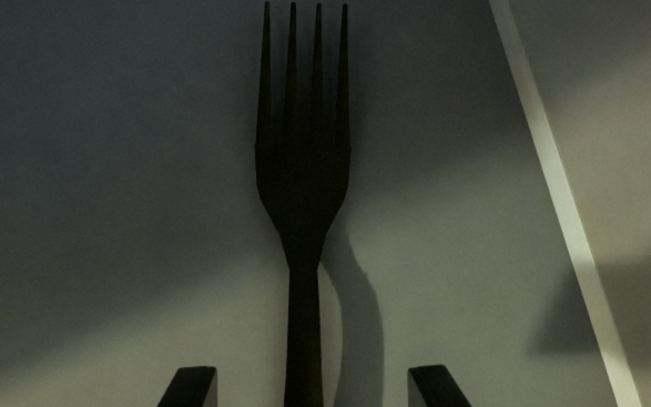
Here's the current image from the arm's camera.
Given 50 centimetres, is the dark utensil at pixel 315,185 nearer the camera than that?

Yes

What's the range from the camera to the spot at pixel 623,326? A rough figure will do. Say it as you would aloud.

Twenty-three centimetres

Work out how far the dark utensil at pixel 315,185 is from the spot at pixel 80,402. A rough figure will do. Say it as you would aloud.

Eight centimetres

distance from camera to the spot at pixel 421,319? A rough figure will do. Say it as you would aloud.

Twenty-four centimetres

At what distance from the camera does the spot at pixel 80,402 appear? A rough figure will do. Say it as you would aloud.

Twenty-three centimetres

